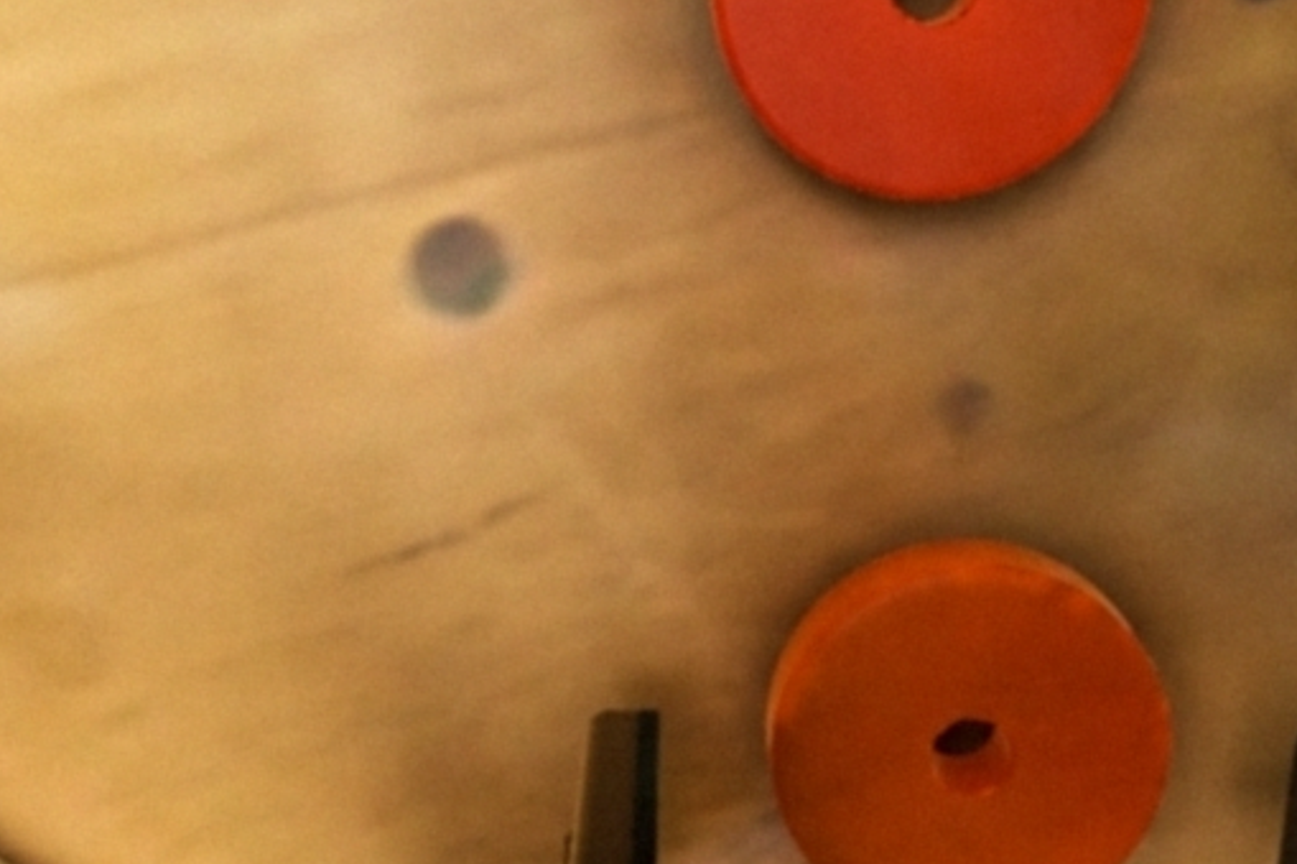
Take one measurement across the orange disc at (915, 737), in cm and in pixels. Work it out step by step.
Real span ≈ 3.8 cm
Opposite edges: (766, 737), (1172, 737)
Apparent span = 1172 - 766 = 406 px
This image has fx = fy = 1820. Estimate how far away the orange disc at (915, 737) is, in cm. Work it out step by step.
Depth = focal length · real span / apparent span = 1820 · 3.8 / 406 = 17.0 cm
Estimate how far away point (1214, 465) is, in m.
0.17
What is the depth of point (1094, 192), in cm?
16.7
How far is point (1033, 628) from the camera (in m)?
0.17
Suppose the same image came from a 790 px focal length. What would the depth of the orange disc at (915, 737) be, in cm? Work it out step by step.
Depth = focal length · real span / apparent span = 790 · 3.8 / 406 = 7.4 cm
